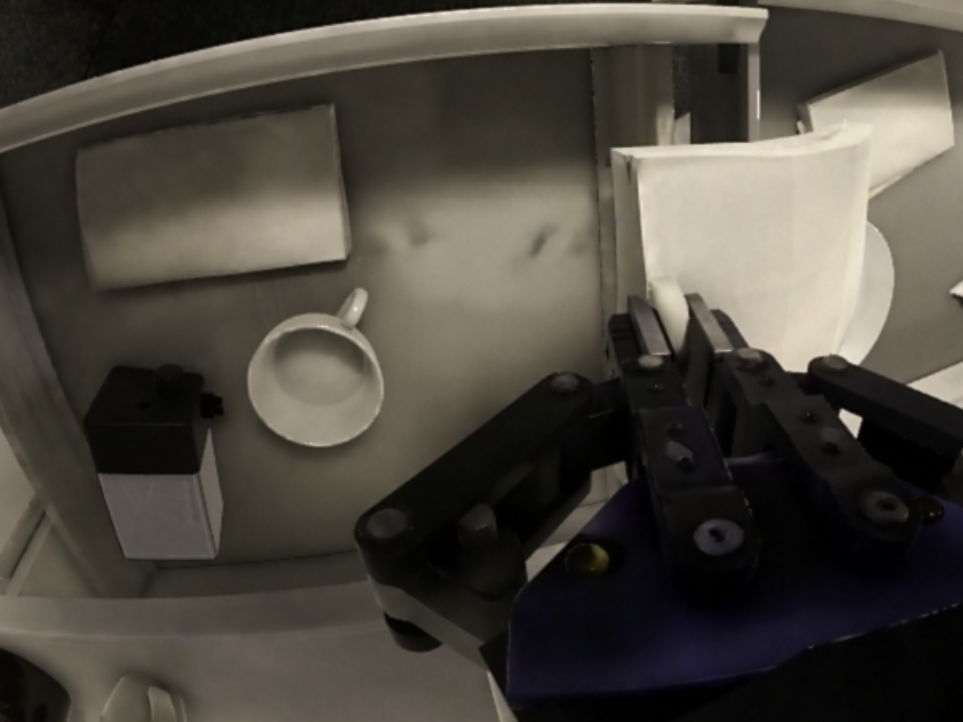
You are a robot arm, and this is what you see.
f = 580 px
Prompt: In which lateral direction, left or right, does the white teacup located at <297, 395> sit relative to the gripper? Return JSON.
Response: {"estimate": "left"}

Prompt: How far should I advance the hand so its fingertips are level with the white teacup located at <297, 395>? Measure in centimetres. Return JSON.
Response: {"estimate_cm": 21.0}

